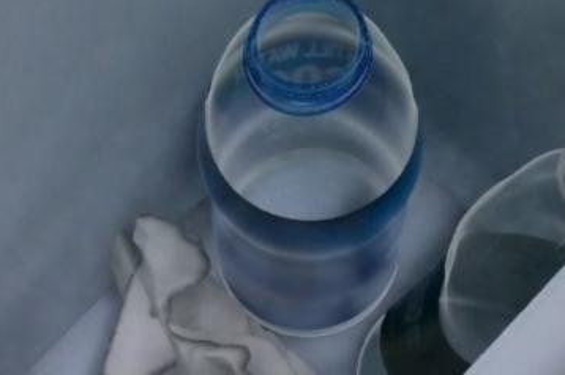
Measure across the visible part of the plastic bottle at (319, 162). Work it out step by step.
Real size ≈ 7.1 cm
Opposite edges: (197, 133), (414, 185)
Size in pixels = √((414 − 197)² + (185 − 133)²) = 223 px
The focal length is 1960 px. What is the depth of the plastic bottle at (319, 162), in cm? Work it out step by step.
Depth = focal length × real size ÷ size in pixels = 1960 × 7.1 ÷ 223 = 62.4 cm
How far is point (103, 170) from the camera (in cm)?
65.1
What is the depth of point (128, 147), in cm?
65.5
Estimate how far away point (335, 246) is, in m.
0.62
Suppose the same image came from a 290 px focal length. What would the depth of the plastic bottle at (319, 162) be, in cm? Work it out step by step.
Depth = focal length × real size ÷ size in pixels = 290 × 7.1 ÷ 223 = 9.2 cm
